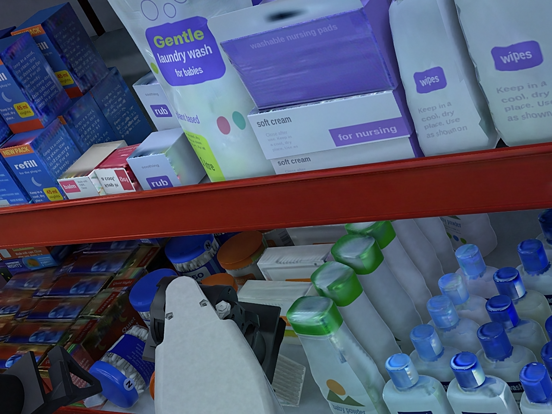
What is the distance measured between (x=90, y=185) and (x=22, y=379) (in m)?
0.276

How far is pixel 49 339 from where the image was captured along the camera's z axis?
3.883 ft

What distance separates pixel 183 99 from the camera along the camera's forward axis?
0.748 m

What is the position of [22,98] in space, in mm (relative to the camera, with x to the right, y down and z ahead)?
(-237, -101, 843)

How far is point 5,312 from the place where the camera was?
130.2cm

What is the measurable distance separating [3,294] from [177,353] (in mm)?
715

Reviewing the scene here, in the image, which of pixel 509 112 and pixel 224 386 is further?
pixel 224 386

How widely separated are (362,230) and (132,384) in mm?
381

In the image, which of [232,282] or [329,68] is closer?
[329,68]

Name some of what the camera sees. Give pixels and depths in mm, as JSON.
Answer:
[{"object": "white cream box", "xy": [284, 127], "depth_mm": 678}]

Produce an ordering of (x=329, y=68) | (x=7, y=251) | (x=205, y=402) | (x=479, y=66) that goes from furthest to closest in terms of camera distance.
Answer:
(x=7, y=251)
(x=205, y=402)
(x=329, y=68)
(x=479, y=66)

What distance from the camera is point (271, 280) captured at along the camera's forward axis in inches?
42.72

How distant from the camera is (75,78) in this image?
34.66 inches

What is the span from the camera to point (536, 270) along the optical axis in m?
0.879

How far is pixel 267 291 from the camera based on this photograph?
1070 mm

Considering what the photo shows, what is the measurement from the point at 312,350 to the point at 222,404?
0.185 meters

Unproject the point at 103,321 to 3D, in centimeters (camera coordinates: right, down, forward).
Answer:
(-22.4, 14.8, 117.1)

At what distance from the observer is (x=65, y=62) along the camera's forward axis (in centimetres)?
87.2
